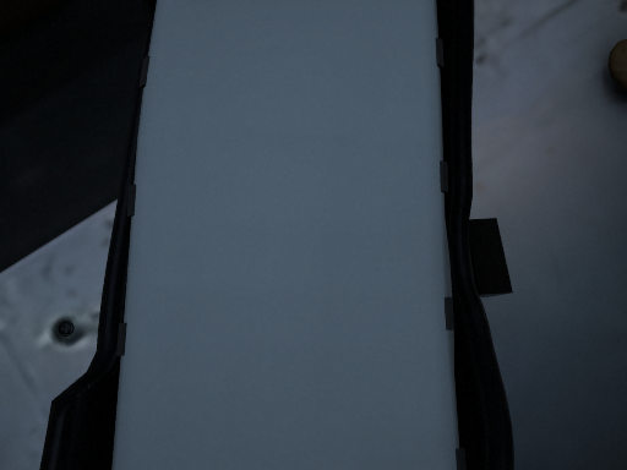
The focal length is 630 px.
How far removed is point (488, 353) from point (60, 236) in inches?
7.93

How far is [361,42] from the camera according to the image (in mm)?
62

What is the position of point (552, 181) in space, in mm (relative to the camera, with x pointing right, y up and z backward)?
(92, 21, -245)

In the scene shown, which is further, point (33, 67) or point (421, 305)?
point (33, 67)

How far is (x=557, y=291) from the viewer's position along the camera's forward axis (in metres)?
0.236

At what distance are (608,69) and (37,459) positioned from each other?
260 mm

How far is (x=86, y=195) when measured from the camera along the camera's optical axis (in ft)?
0.831

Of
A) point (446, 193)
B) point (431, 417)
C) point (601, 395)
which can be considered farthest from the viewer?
point (601, 395)

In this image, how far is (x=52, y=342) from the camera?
0.741ft

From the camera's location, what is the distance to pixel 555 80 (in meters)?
0.254

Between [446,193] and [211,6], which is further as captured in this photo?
[446,193]

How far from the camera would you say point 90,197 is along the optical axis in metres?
0.253

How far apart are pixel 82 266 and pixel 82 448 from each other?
0.183 metres

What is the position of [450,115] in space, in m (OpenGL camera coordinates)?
(0.017, 0.015, -0.077)

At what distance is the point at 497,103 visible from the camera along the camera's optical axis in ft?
0.822

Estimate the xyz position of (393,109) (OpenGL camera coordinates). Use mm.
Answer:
(8, 12, -61)

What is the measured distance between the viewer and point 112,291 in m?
0.068

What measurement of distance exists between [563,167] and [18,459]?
225 millimetres

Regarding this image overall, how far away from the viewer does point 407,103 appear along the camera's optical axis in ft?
0.200

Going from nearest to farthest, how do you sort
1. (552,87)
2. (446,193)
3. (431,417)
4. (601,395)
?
(431,417) → (446,193) → (601,395) → (552,87)

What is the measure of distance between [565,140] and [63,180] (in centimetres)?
20.0

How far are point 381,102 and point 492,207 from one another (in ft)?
0.627

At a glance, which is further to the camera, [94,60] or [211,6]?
[94,60]
